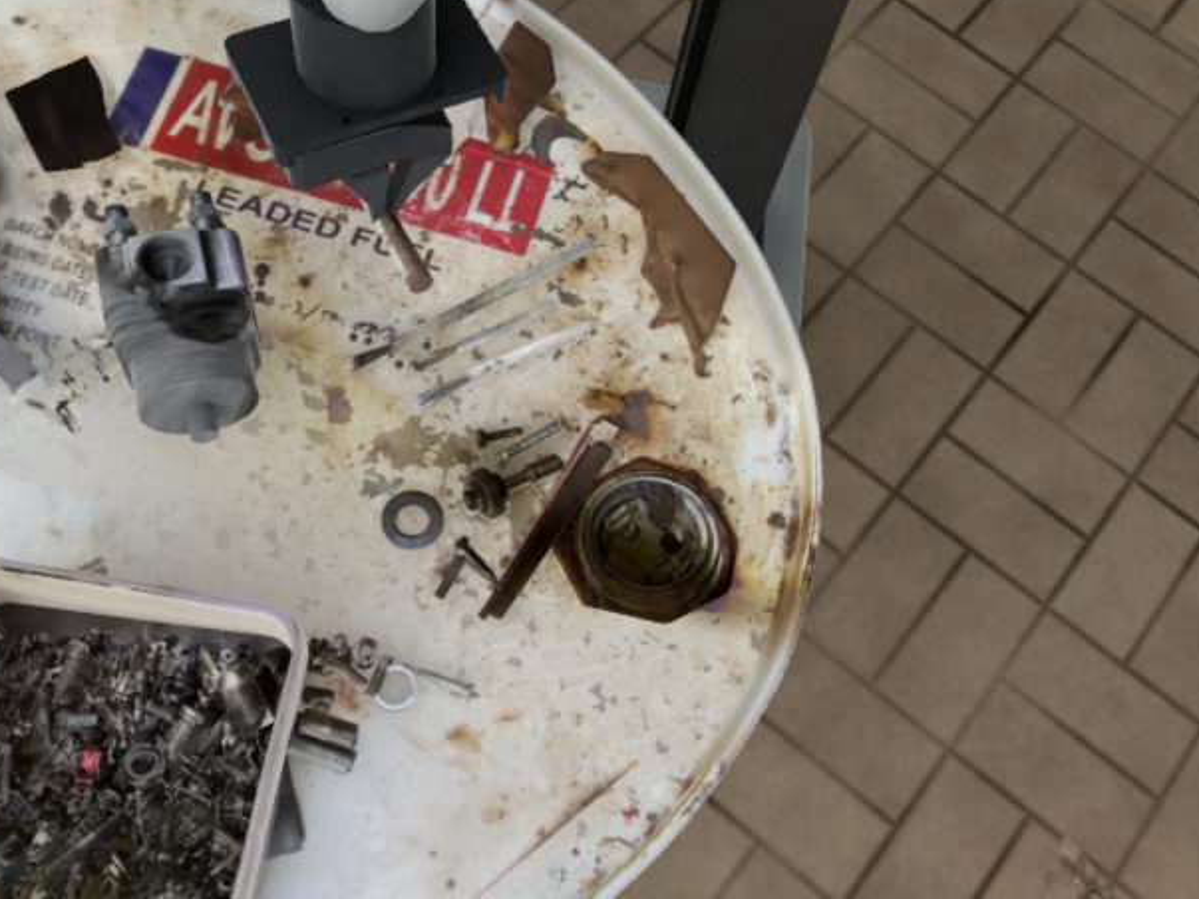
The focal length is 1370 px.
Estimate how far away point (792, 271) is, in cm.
152.8
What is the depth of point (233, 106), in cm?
72.1
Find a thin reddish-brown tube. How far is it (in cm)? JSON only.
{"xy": [420, 273], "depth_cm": 62.5}
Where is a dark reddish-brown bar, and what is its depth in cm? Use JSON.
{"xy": [510, 581], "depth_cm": 63.1}
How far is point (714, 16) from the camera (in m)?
1.132
